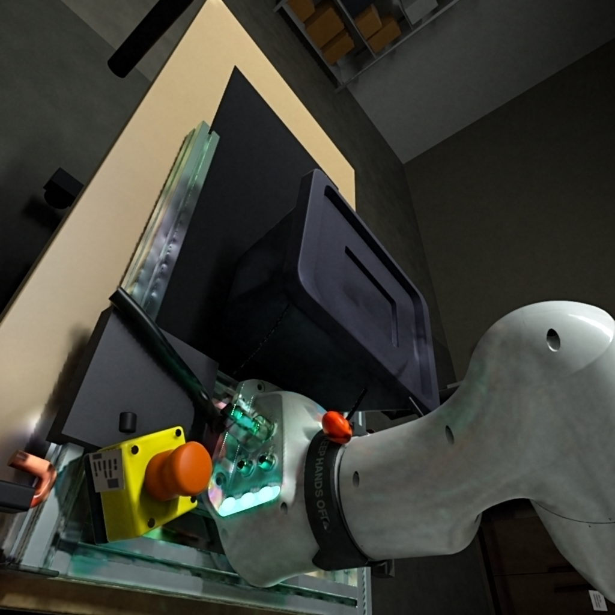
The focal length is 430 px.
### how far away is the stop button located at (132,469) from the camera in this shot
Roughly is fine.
~34 centimetres

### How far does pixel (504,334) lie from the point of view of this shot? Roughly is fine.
~29 centimetres

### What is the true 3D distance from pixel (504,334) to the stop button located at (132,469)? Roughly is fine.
~30 centimetres

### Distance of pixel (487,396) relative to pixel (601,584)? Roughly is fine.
~17 centimetres

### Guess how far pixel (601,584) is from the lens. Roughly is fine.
~31 centimetres

